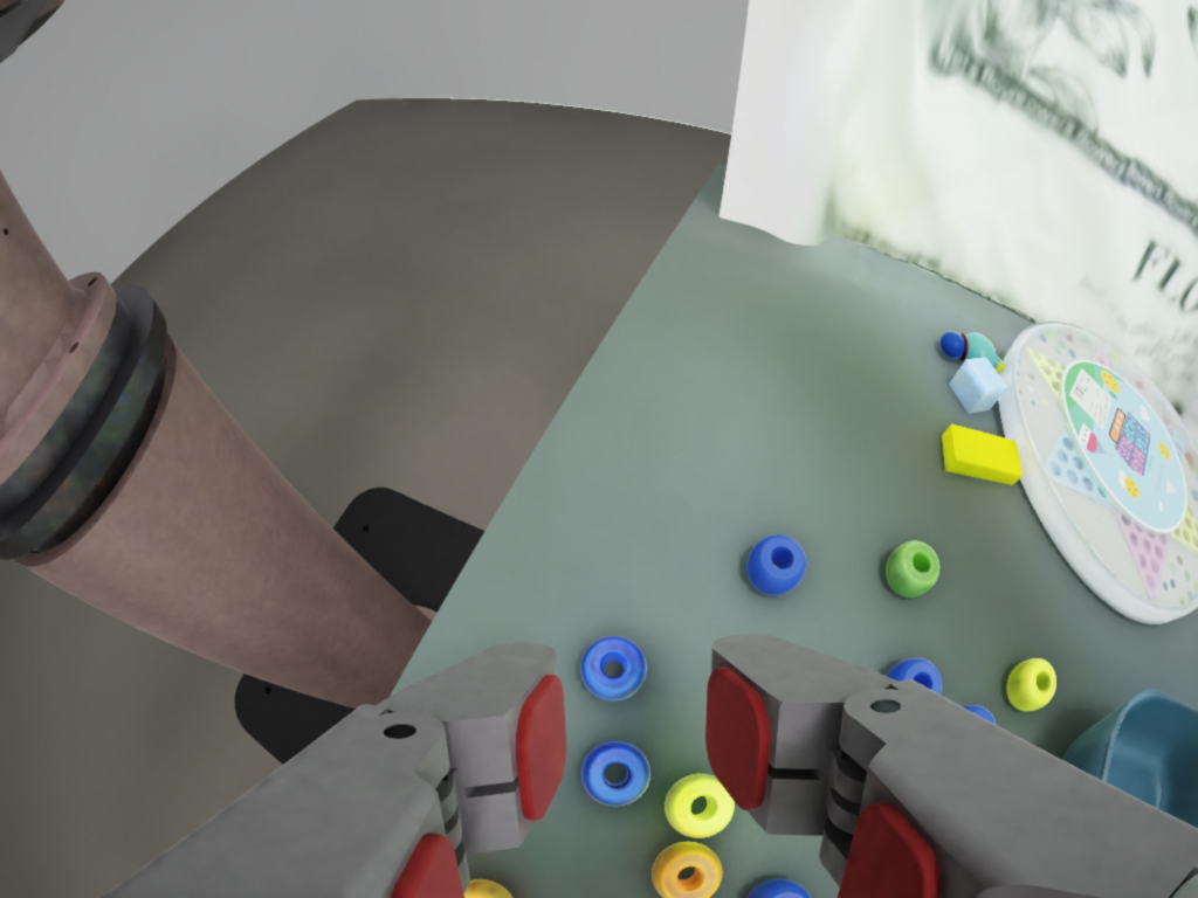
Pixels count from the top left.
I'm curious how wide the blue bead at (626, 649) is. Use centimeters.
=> 2.8
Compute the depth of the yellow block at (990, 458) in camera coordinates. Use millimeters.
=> 266
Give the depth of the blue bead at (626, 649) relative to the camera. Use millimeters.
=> 209
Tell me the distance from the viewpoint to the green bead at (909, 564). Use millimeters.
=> 225
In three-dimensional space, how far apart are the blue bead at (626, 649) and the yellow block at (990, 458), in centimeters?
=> 25.4
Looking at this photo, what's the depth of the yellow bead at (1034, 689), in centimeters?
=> 18.1
